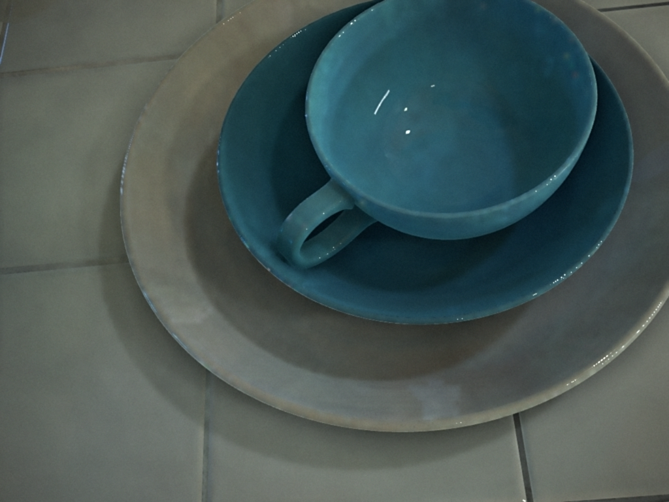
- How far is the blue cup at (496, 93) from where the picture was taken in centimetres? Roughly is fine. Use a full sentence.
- The blue cup at (496, 93) is at a depth of 35cm.
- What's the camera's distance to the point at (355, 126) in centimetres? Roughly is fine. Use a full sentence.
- The point at (355, 126) sits 35cm from the camera.
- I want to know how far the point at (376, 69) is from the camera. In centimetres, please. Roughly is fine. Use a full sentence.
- The camera sees the point at (376, 69) at a depth of 35cm.
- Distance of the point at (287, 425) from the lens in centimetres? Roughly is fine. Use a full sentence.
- The estimated depth of the point at (287, 425) from the camera is 32cm.
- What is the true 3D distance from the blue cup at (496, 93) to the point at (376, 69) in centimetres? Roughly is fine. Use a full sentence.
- A straight line from the blue cup at (496, 93) to the point at (376, 69) would be 5cm long.
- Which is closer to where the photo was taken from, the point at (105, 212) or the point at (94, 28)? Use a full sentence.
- Depth-wise, of the point at (105, 212) and the point at (94, 28), the nearer is the point at (105, 212).
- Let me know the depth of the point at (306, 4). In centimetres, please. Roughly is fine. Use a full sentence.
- The point at (306, 4) is at a depth of 39cm.
